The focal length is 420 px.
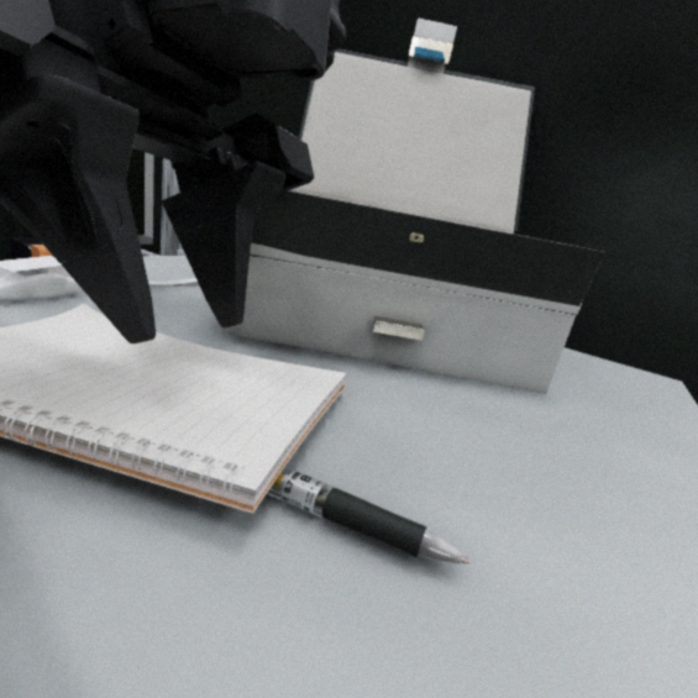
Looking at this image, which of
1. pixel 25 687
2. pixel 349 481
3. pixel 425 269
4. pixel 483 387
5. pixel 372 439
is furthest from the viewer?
pixel 483 387

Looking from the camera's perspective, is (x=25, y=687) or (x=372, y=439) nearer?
(x=25, y=687)

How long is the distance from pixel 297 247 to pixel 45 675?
0.25 metres

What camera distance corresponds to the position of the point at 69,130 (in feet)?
0.40

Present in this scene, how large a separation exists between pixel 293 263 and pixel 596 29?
45.9cm

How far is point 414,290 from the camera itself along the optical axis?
30.5cm

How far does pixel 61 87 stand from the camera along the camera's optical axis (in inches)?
4.35

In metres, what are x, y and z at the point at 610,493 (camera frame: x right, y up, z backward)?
(0.132, -0.073, -0.211)

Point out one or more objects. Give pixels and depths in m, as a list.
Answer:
- white notebook [50, 383]: 0.179 m
- black pen [344, 514]: 0.149 m

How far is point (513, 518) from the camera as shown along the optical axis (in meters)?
0.18

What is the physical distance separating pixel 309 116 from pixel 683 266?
0.44 meters

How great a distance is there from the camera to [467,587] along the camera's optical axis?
0.14 metres

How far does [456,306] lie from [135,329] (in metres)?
0.22

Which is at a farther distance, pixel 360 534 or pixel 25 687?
pixel 360 534

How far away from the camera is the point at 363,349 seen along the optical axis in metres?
0.32

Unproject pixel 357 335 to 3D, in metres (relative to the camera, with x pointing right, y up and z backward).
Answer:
(0.007, 0.010, -0.318)

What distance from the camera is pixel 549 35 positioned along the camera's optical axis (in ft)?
1.63

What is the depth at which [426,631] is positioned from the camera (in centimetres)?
12.2
